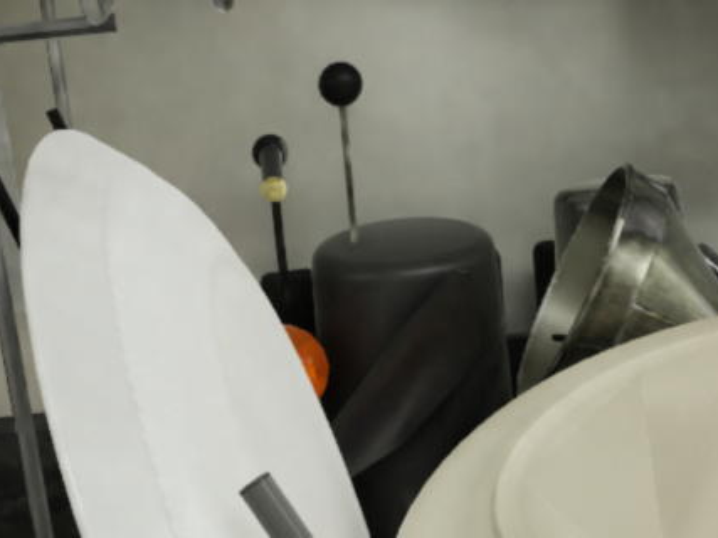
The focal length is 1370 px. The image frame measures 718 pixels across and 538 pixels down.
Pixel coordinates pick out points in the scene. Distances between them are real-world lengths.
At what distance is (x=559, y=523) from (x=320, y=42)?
366 mm

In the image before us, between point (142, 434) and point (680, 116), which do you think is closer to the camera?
point (142, 434)

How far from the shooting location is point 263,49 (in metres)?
0.670

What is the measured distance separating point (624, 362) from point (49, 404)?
19.8cm

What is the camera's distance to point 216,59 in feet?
2.196

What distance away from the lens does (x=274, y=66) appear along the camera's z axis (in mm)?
673

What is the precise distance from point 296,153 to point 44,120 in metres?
0.124

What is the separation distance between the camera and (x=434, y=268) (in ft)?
1.889

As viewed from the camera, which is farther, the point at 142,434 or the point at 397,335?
the point at 397,335

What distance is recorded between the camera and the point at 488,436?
422 millimetres

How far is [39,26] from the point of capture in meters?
0.297

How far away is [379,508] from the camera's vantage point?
60.8 centimetres

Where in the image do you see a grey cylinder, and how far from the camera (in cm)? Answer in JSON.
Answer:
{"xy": [288, 520], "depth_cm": 29.3}

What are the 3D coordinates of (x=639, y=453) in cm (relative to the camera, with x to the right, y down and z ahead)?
(7.7, 5.1, 37.7)

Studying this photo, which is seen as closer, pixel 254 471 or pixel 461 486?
pixel 254 471

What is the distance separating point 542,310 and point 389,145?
0.460 feet

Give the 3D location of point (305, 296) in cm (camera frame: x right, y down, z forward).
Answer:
(-2.6, 1.4, 67.0)

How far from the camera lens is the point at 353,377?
595 millimetres
